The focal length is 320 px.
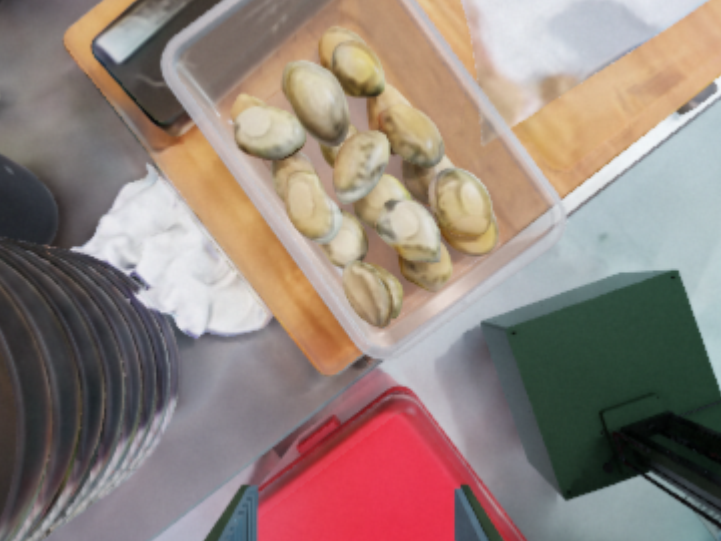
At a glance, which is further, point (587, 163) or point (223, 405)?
point (223, 405)

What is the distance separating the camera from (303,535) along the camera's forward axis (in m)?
0.64

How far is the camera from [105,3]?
11.72 inches

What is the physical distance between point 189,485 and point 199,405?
81 millimetres

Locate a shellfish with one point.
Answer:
(361, 175)

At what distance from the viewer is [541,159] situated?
28.4 cm

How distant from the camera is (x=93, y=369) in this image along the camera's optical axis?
0.18 metres

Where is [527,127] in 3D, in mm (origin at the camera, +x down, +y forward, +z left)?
(-121, 286, -145)

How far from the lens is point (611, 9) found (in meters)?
0.29

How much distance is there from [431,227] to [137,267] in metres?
0.25

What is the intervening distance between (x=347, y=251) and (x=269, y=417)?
0.619ft

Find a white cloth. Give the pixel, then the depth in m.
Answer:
(147, 219), 0.302 m

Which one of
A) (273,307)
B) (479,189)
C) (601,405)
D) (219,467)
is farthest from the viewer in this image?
(601,405)

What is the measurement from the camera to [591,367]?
0.88 metres

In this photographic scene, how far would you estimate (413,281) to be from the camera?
26.9cm

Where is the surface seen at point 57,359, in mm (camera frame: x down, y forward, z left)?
(46, 161, 154)

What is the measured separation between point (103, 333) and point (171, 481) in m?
0.21

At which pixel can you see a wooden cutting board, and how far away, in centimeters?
(659,75), 28.6 centimeters

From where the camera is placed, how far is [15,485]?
0.14 m

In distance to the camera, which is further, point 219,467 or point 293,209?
point 219,467
